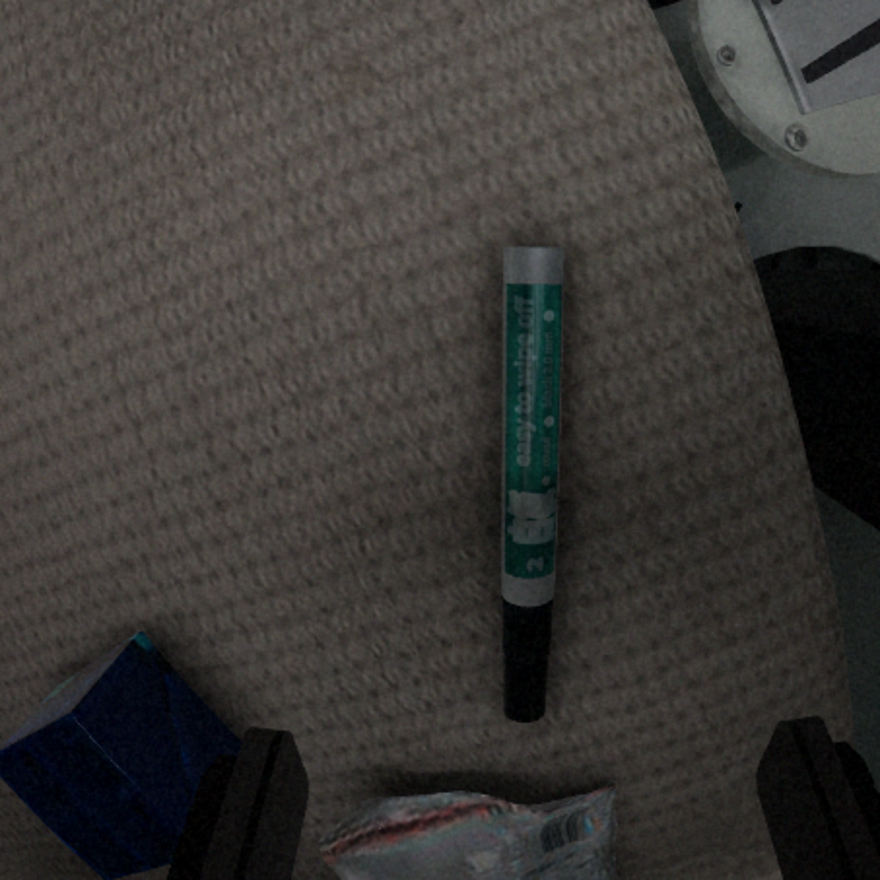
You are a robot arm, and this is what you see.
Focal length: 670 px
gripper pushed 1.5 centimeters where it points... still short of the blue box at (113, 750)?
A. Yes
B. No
A

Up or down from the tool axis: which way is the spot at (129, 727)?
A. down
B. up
A

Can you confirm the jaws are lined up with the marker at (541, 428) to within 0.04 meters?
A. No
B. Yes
B

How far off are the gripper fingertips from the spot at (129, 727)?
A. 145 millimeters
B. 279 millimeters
A

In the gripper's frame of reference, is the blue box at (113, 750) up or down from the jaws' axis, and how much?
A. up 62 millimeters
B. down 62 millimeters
B

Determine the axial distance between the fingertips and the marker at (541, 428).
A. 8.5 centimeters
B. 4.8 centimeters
A

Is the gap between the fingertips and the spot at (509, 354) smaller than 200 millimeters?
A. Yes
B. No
A

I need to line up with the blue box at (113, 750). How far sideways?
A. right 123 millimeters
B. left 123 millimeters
B

